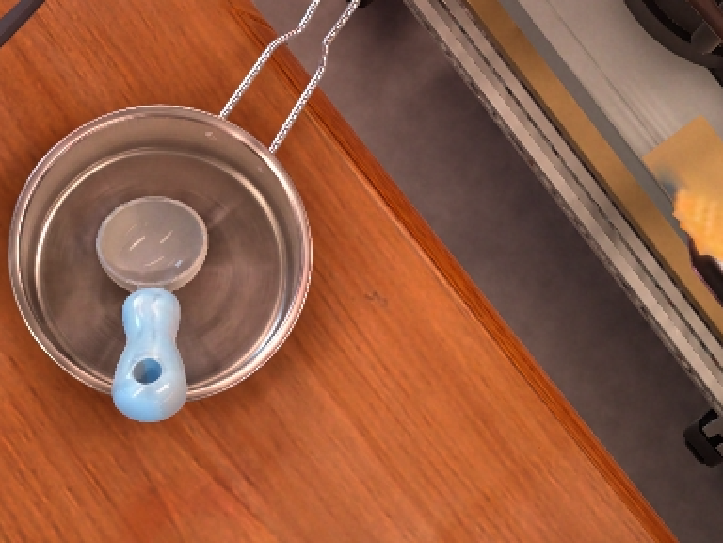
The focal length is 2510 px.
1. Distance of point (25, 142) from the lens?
I'd say 0.85 m.
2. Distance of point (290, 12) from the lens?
I'd say 1.52 m.
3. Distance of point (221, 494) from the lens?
I'd say 0.83 m.
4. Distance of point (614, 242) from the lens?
I'd say 1.37 m.
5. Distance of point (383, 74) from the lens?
I'd say 1.52 m.
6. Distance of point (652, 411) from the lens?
I'd say 1.49 m.
